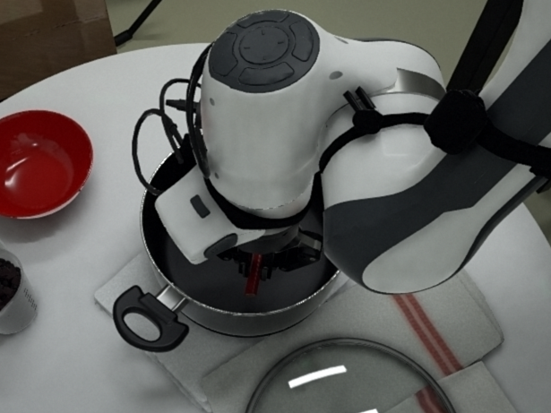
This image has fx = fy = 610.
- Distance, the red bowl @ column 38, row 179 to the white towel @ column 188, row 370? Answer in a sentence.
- A string stretched from the red bowl @ column 38, row 179 to the white towel @ column 188, row 370 would measure 331 mm.
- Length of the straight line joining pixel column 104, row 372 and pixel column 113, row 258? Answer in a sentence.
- The distance separating pixel column 104, row 372 and pixel column 113, row 258 is roughly 143 mm.
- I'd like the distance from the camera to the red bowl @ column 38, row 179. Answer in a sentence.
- Seen from the camera, the red bowl @ column 38, row 179 lies at a depth of 808 mm.
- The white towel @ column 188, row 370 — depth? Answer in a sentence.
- The distance from the camera to the white towel @ column 188, row 370 is 697 mm.
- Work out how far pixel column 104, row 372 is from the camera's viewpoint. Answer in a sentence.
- Judging by eye, pixel column 104, row 372 is 698 mm from the camera.
